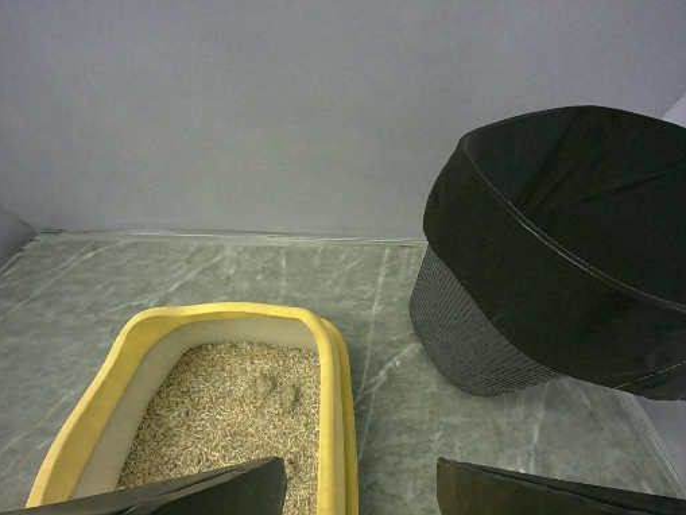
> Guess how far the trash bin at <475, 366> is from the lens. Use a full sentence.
Seen from the camera, the trash bin at <475, 366> lies at a depth of 30.5 centimeters.
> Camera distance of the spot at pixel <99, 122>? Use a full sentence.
Measured from the camera, the spot at pixel <99, 122> is 39.7 centimeters away.
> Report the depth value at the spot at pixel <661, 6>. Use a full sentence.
In camera coordinates, the spot at pixel <661, 6> has a depth of 30.2 centimeters.
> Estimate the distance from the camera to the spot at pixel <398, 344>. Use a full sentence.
In camera coordinates, the spot at pixel <398, 344> has a depth of 42.3 centimeters.
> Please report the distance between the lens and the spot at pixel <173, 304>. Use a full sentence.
The distance from the camera to the spot at pixel <173, 304> is 46.0 centimeters.
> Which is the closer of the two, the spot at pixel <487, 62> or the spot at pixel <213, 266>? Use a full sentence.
Of the spot at pixel <487, 62> and the spot at pixel <213, 266>, the shallower in depth is the spot at pixel <487, 62>.
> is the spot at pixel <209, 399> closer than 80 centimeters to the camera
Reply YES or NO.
YES
